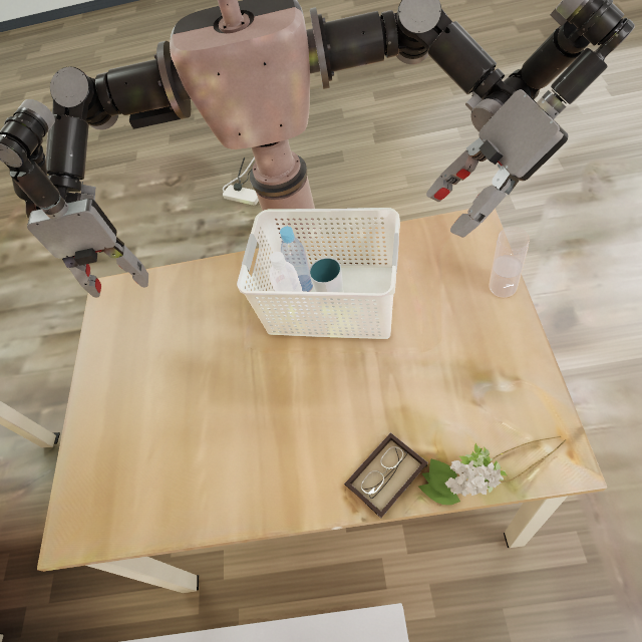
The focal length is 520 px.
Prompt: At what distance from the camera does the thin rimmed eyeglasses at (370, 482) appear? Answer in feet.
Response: About 3.5 ft

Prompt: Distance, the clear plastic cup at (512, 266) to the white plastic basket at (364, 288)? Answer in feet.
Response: About 1.2 ft

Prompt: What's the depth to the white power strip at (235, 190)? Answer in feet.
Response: About 8.9 ft

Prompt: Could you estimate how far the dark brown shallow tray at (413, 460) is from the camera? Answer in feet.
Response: About 3.6 ft

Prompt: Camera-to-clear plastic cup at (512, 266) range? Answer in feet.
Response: About 3.9 ft

